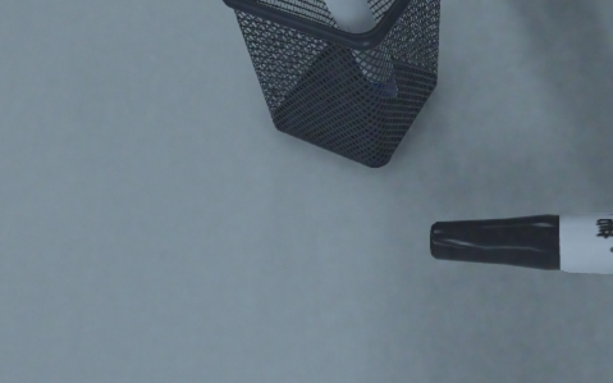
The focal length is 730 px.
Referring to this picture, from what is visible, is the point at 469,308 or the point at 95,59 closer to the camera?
the point at 469,308

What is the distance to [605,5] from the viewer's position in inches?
15.95

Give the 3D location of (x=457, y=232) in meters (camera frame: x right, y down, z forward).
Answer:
(0.039, 0.010, 0.185)

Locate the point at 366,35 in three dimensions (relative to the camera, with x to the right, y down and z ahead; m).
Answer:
(0.024, -0.062, 0.286)

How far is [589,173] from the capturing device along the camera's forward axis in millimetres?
346

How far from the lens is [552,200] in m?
0.341

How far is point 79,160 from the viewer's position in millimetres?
399

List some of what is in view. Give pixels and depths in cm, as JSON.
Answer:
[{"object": "black mesh pen holder", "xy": [332, 80], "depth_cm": 31.9}]

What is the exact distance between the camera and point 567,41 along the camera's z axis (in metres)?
0.394

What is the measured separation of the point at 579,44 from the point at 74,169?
11.14 inches

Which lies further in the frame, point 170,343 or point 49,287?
point 49,287

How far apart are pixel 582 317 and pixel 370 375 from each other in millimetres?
94

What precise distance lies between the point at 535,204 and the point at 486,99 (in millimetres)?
69

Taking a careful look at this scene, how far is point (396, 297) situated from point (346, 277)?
0.083 ft

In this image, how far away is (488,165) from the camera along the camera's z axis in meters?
0.357

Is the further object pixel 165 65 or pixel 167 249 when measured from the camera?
pixel 165 65

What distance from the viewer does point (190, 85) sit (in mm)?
418

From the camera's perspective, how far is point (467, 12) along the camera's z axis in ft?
1.372
